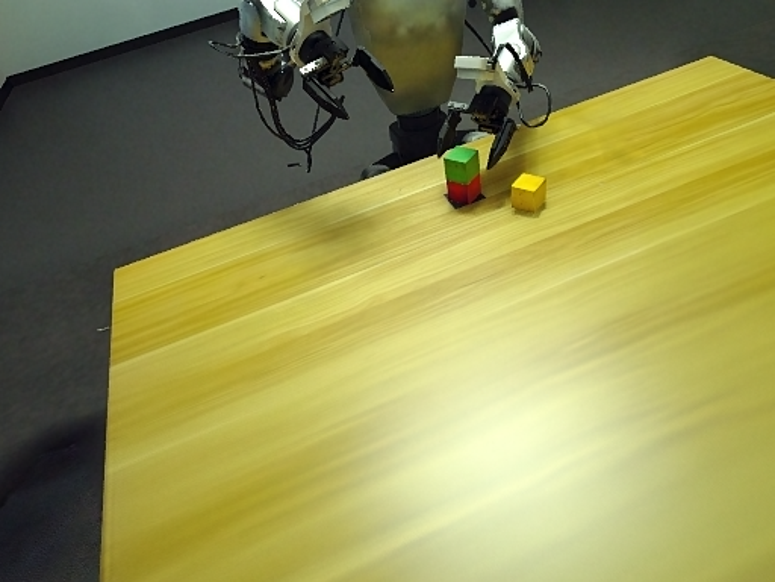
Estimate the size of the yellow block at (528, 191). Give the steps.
Real size ≈ 5.3 cm
Opposite edges: (524, 210), (532, 175)
Size in pixels = √((532 - 524)² + (210 - 175)²) = 36 px
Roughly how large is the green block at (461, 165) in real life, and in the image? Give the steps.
Real size ≈ 5.5 cm
Opposite edges: (461, 147), (461, 183)
Size in pixels = 183 - 147 = 36 px
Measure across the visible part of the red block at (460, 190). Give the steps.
Real size ≈ 5.4 cm
Opposite edges: (448, 194), (481, 186)
Size in pixels = √((481 - 448)² + (194 - 186)²) = 34 px
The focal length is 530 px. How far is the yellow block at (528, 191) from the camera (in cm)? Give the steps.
Distance from the camera = focal length × real size / size in pixels = 530 × 5.3 / 36 = 78.0 cm
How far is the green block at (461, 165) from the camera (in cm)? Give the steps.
Distance from the camera = focal length × real size / size in pixels = 530 × 5.5 / 36 = 81.0 cm
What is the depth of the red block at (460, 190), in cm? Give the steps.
Distance from the camera = focal length × real size / size in pixels = 530 × 5.4 / 34 = 84.2 cm
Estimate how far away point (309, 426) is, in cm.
60.6
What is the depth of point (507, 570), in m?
0.46
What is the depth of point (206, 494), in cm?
56.8
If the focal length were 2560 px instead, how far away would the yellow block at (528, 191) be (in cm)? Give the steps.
Distance from the camera = focal length × real size / size in pixels = 2560 × 5.3 / 36 = 376.9 cm
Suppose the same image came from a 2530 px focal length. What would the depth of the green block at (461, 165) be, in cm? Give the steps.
Distance from the camera = focal length × real size / size in pixels = 2530 × 5.5 / 36 = 386.5 cm
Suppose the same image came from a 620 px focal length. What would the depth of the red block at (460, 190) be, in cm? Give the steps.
Distance from the camera = focal length × real size / size in pixels = 620 × 5.4 / 34 = 98.5 cm
